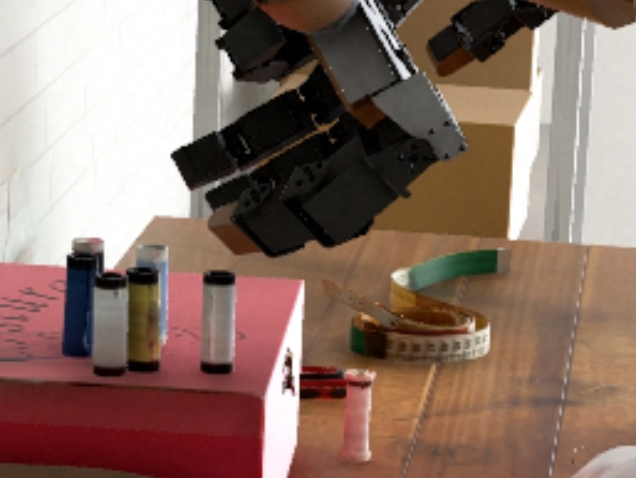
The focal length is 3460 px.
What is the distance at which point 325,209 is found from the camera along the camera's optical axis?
1.815m

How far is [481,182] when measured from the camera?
12.791ft

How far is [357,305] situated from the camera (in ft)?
8.088

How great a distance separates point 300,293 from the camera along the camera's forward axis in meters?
2.144

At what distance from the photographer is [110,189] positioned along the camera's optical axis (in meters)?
3.292

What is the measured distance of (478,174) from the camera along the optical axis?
12.787ft

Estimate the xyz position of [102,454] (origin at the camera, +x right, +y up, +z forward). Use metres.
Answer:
(-0.118, -0.118, 1.893)

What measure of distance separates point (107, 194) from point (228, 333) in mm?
1376

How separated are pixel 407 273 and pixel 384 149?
0.846 m

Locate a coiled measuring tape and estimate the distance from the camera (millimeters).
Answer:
(404,328), 2438 millimeters

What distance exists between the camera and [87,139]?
3139mm

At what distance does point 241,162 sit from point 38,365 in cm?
16.5

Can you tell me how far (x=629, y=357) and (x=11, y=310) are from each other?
1.922 feet

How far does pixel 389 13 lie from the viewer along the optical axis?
2.314 m

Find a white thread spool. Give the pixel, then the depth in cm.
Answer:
(221,313), 191.0 cm

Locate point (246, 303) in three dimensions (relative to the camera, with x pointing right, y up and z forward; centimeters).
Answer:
(-4.4, -3.9, 209.8)
